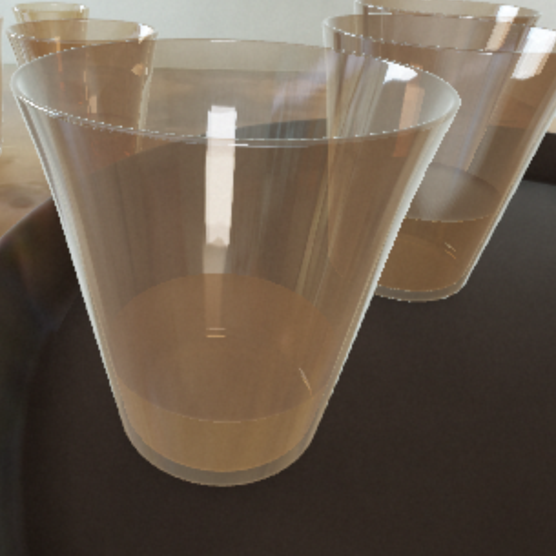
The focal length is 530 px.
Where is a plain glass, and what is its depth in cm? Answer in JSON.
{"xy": [223, 163], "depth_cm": 6.6}
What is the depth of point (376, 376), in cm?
15.1
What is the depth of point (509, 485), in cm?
12.2
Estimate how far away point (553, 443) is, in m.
0.13
